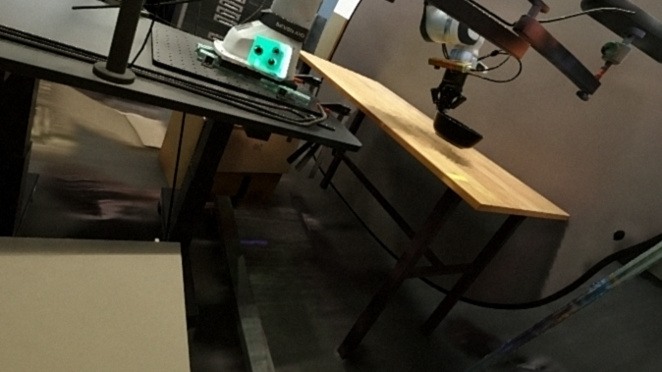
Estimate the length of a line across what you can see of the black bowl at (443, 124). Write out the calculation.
Physical size ≈ 15.0 cm
Edge pixels: (434, 120), (476, 144)
Apparent size = √((476 − 434)² + (144 − 120)²) = 48 px
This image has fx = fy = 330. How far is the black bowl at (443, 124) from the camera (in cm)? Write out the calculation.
Distance from the camera = focal length × physical size ÷ apparent size = 330 × 15.0 ÷ 48 = 103.1 cm
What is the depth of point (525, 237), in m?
1.261
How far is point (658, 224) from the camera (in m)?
0.967
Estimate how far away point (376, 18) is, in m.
2.041
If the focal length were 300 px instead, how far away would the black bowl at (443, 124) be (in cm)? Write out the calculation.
Distance from the camera = focal length × physical size ÷ apparent size = 300 × 15.0 ÷ 48 = 93.8 cm
